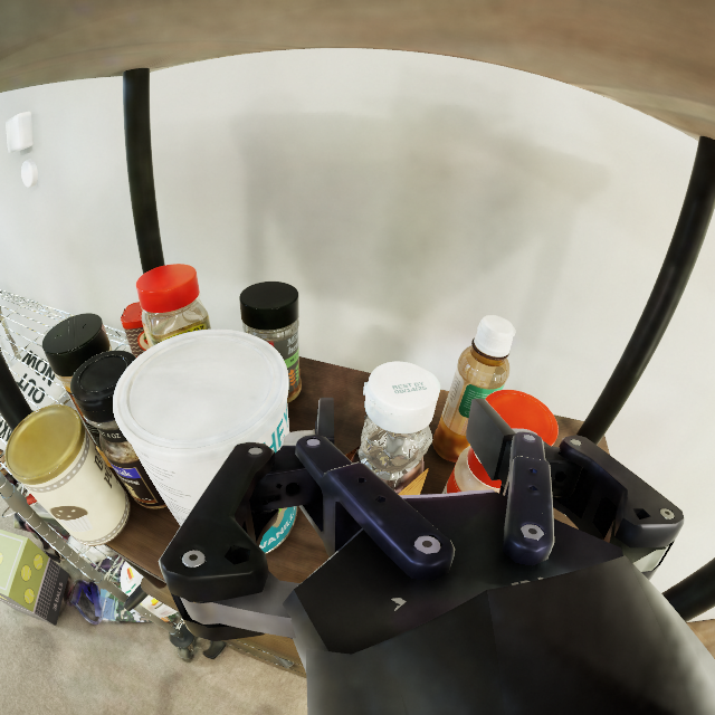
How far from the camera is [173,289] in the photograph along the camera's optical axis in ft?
0.870

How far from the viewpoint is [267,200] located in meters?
0.456

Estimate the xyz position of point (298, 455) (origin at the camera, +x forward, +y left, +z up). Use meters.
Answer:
(0.113, 0.019, -0.031)

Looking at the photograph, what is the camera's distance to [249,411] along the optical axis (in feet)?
0.590

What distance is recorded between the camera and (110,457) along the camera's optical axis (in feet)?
0.710

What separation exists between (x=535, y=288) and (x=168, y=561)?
1.529ft

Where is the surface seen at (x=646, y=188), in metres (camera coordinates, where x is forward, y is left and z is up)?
(0.305, -0.340, 0.199)

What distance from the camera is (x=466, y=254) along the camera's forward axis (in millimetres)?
426

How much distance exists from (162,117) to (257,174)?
0.645ft

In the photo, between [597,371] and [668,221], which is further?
[597,371]

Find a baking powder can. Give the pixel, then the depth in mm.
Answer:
[73,494], 188 mm

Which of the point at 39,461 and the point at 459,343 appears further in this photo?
the point at 459,343

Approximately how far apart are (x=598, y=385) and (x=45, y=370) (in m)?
1.433

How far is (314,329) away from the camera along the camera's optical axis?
0.553 m

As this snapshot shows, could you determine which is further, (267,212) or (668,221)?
(267,212)

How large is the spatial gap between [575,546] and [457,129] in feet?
1.352

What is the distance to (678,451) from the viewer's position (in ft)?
1.558

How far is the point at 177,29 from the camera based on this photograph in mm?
142
